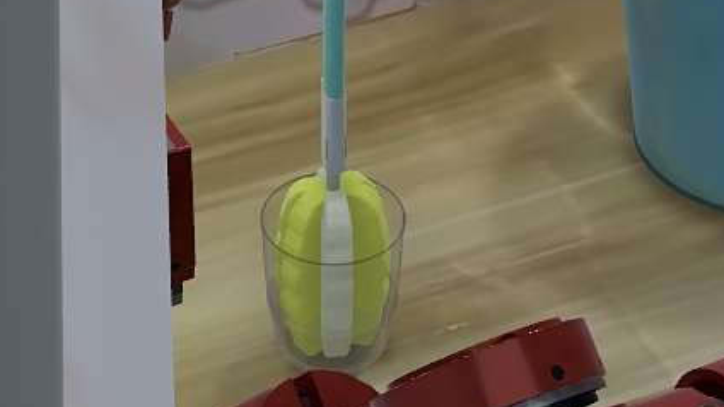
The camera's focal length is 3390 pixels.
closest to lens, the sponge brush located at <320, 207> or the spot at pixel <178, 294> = spot at pixel <178, 294>
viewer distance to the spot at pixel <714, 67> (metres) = 1.79
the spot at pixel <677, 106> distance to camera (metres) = 1.83
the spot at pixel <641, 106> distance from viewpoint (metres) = 1.87
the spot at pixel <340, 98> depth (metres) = 1.66
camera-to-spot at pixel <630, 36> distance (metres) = 1.85
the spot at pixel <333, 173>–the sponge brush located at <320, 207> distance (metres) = 0.02
